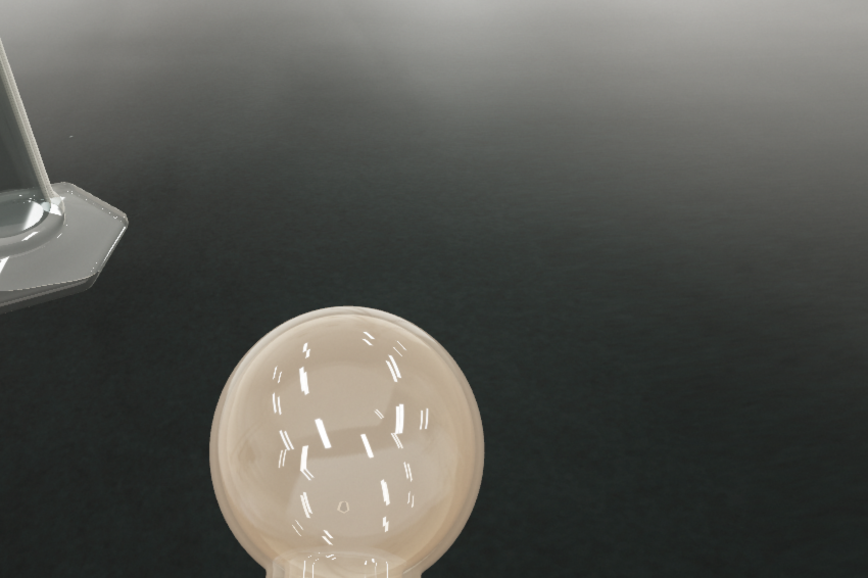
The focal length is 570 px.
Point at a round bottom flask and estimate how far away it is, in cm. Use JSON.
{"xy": [338, 530], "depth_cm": 7.9}
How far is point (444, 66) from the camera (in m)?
0.319
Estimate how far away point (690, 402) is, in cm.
14.3
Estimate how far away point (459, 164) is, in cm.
23.2
